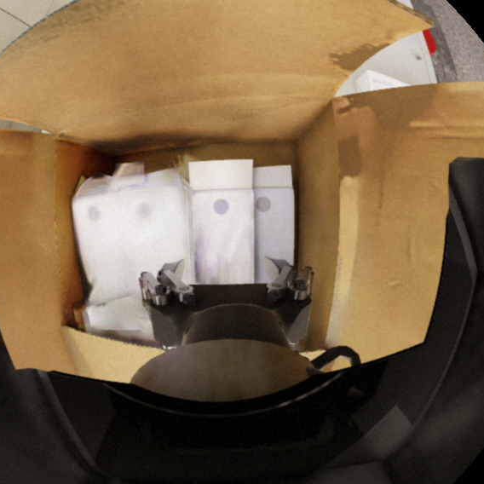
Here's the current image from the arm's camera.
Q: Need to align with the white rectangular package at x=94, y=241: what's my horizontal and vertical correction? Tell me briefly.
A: Move 0.160 meters to the left and 0.012 meters up.
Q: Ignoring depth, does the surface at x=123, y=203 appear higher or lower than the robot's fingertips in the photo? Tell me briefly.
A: The surface at x=123, y=203 is higher in the photo.
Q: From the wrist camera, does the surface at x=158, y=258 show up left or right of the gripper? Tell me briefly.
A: left
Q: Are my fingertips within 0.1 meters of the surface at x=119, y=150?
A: no
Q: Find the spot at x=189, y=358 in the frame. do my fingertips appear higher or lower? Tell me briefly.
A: In the frame, the fingertips appear higher than the spot at x=189, y=358.
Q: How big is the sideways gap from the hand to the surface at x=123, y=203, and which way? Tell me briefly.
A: Just about 0.115 meters to the left.
